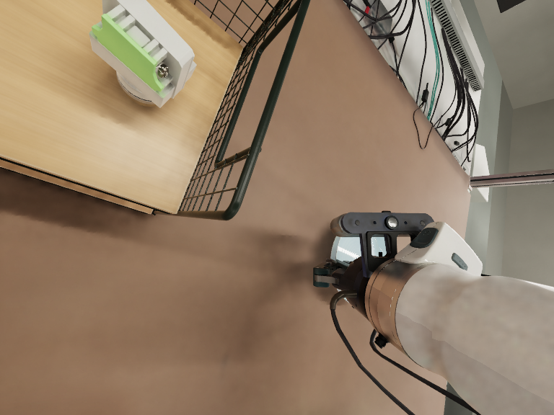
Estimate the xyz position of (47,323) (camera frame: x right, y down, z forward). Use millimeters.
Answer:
(-244, 123, 234)

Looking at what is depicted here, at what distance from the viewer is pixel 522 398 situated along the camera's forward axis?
10.0 centimetres

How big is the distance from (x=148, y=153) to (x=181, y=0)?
0.117m

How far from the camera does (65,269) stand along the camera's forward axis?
9.53 inches

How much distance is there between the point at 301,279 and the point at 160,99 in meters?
0.390

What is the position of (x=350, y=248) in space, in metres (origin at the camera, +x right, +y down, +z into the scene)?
(0.154, 0.085, 0.460)

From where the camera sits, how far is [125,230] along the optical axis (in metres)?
0.273

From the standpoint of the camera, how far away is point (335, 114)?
0.495 metres

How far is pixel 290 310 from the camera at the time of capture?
0.418m

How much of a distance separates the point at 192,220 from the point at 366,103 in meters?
0.516

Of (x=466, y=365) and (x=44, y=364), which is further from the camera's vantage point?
(x=44, y=364)

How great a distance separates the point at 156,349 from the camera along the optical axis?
0.291m

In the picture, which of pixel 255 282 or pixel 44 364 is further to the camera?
pixel 255 282

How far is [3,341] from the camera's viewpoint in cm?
21.6

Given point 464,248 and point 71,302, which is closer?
point 464,248

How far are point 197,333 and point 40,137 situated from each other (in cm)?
29.9

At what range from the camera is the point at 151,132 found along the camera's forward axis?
148 mm
